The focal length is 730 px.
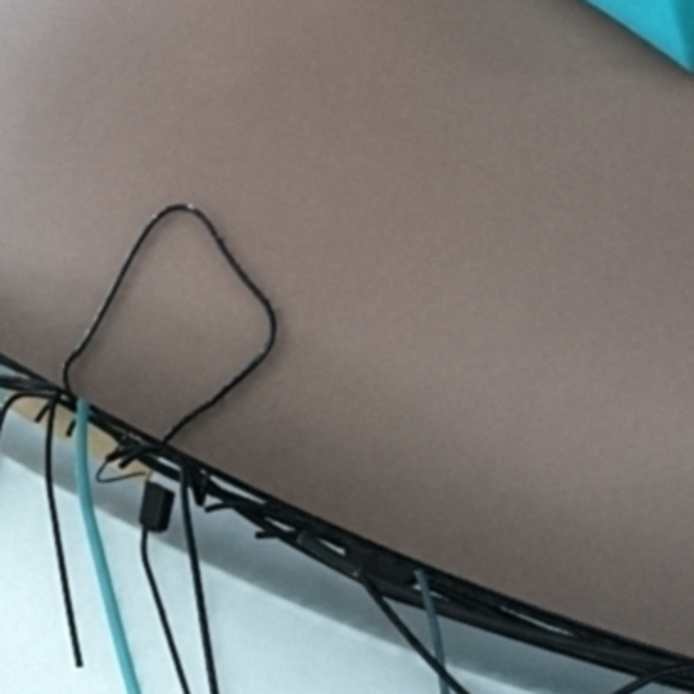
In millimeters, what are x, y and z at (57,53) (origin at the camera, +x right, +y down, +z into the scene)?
(-254, -258, 571)

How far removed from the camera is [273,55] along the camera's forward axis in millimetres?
435

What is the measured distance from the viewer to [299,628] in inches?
12.81

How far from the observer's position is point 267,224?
1.301 ft

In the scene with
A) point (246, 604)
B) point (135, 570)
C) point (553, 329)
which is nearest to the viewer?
point (553, 329)

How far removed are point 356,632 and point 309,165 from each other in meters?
0.24

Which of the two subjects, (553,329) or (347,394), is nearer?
(553,329)

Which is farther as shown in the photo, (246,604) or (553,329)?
(246,604)

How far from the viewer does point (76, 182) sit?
494 millimetres

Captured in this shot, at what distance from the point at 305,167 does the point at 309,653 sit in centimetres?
25.4

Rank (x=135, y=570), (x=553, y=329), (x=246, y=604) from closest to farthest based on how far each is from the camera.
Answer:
1. (x=553, y=329)
2. (x=246, y=604)
3. (x=135, y=570)

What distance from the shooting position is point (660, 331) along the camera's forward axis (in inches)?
11.14

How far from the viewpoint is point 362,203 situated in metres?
0.37

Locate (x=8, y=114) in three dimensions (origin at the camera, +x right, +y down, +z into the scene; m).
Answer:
(-0.303, -0.205, 0.580)

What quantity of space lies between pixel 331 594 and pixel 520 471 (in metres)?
0.17

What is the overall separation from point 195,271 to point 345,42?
0.16 m

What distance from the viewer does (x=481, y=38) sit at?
1.193 ft

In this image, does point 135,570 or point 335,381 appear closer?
point 335,381

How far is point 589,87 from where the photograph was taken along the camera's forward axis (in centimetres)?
32.6

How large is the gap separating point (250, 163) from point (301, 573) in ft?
0.85

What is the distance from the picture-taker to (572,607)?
0.881 feet

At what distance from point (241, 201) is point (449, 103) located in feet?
0.43

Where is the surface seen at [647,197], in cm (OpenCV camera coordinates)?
(13.4, -5.9, 29.9)
